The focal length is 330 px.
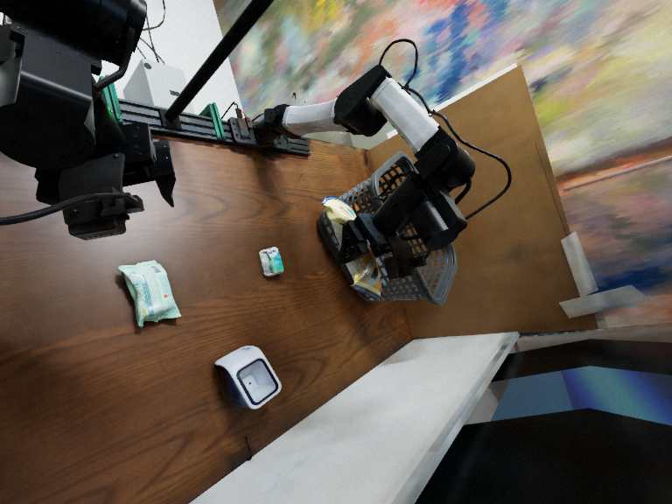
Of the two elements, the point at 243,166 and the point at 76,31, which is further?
the point at 243,166

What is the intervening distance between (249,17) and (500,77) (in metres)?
0.877

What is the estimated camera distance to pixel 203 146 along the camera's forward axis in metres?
0.816

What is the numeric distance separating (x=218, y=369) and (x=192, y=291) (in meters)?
0.173

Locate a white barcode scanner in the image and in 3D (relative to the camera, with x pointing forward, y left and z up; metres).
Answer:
(245, 374), at (0.702, 0.194, -0.263)

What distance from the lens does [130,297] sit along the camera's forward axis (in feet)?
2.023

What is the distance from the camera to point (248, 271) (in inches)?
32.46

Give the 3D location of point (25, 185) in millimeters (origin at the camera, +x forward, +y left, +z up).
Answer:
(543, 513, 111)

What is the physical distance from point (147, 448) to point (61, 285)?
317 millimetres

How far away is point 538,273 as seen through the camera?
103.2 cm

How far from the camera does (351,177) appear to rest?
1.281 metres

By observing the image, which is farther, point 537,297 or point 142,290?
point 537,297

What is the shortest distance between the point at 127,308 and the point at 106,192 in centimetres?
39.8

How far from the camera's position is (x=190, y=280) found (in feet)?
2.324

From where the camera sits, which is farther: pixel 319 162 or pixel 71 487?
pixel 319 162

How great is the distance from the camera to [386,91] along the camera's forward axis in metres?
0.595

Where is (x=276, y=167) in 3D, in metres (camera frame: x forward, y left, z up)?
(0.989, 0.178, 0.254)

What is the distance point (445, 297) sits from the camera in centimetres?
98.5
